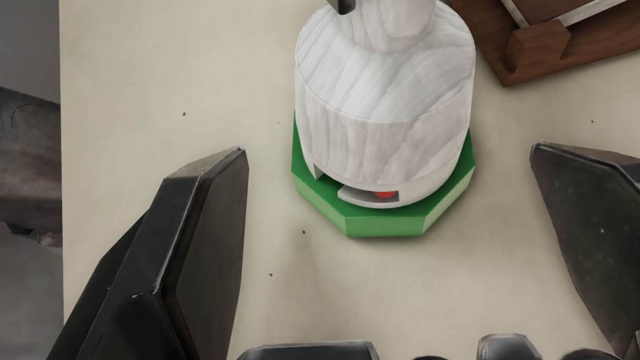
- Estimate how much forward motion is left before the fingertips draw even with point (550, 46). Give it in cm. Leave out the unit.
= 3.5
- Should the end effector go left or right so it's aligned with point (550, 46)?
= right
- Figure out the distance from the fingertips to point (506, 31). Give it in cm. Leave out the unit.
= 6.7
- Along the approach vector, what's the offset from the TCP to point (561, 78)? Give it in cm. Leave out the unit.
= 4.1
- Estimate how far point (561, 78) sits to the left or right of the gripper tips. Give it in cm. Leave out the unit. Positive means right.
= 5.6
